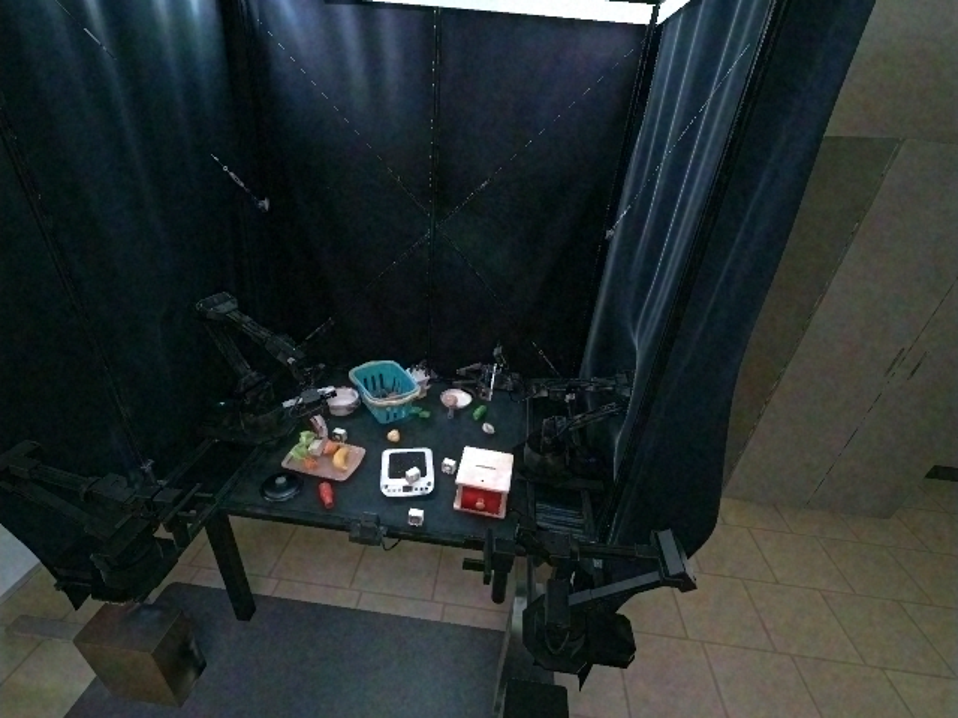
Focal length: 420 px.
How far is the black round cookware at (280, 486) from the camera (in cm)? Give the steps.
Real span ≈ 11.3 cm
Edge pixels: (260, 486), (301, 486)
Apparent span = 301 - 260 = 41 px
Depth = focal length · real span / apparent span = 420 · 11.3 / 41 = 115.8 cm
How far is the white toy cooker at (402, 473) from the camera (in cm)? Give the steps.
Real span ≈ 15.3 cm
Edge pixels: (382, 473), (433, 473)
Apparent span = 433 - 382 = 51 px
Depth = focal length · real span / apparent span = 420 · 15.3 / 51 = 126.0 cm
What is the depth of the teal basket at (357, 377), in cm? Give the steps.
Real span ≈ 18.3 cm
Edge pixels: (365, 403), (405, 372)
Apparent span = √((405 - 365)² + (403 - 372)²) = 51 px
Depth = focal length · real span / apparent span = 420 · 18.3 / 51 = 150.7 cm
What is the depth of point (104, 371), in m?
0.943
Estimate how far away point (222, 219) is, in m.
1.286
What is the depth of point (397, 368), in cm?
160.5
